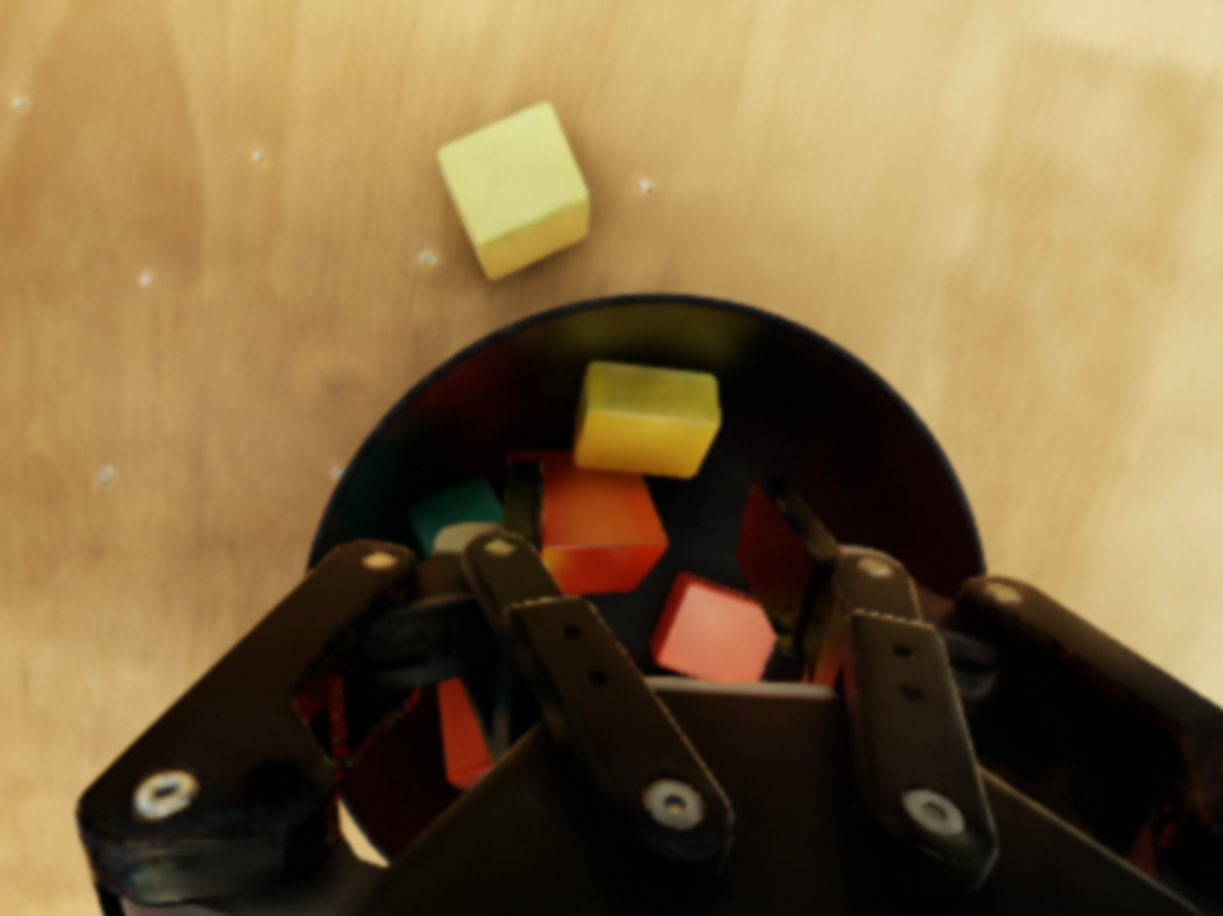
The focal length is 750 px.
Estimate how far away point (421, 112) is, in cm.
22.5
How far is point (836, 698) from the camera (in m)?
0.096
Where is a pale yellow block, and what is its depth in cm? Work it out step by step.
Pixel: (515, 220)
Opposite edges: (489, 125), (548, 254)
Size in pixels = √((548 - 489)² + (254 - 125)²) = 142 px
Physical size ≈ 4.0 cm
Depth = focal length · physical size / size in pixels = 750 · 4.0 / 142 = 21.1 cm
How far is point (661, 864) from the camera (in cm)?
6.7
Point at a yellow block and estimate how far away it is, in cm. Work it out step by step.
Pixel: (611, 418)
Opposite edges: (578, 412), (717, 428)
Size in pixels = √((717 - 578)² + (428 - 412)²) = 140 px
Physical size ≈ 3.8 cm
Depth = focal length · physical size / size in pixels = 750 · 3.8 / 140 = 20.4 cm
